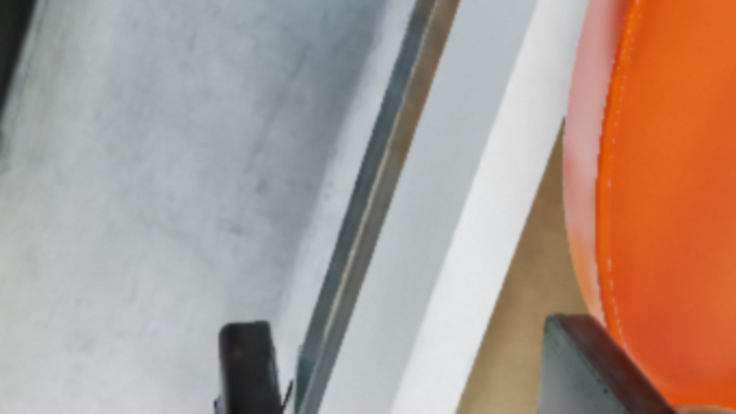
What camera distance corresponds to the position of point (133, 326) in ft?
2.598

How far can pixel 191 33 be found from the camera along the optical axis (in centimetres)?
76.9

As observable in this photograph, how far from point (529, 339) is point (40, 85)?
0.528m

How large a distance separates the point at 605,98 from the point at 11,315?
667 mm

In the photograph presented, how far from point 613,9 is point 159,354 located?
64.2 centimetres

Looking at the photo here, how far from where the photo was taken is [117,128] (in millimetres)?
774

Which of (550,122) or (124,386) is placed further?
(124,386)

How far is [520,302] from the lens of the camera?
0.990 feet

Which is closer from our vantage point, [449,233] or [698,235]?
[449,233]

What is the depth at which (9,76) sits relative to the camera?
0.700 m

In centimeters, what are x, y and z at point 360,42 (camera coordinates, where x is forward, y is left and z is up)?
(77.6, 0.6, 11.4)

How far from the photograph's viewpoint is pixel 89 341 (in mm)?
791

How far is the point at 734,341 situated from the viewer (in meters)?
0.279

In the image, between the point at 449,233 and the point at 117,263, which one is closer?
the point at 449,233

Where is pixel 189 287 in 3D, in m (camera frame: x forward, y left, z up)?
(0.790, 0.129, -0.058)

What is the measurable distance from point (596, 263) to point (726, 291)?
0.074 m

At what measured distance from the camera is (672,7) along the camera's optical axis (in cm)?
22.8

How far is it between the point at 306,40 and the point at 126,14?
126 mm

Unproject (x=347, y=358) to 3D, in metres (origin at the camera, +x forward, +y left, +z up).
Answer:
(0.345, 0.006, -0.047)

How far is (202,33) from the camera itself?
770 mm

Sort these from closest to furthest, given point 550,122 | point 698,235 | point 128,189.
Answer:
1. point 550,122
2. point 698,235
3. point 128,189

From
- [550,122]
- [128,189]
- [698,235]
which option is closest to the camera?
[550,122]

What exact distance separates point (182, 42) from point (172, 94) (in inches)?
1.45
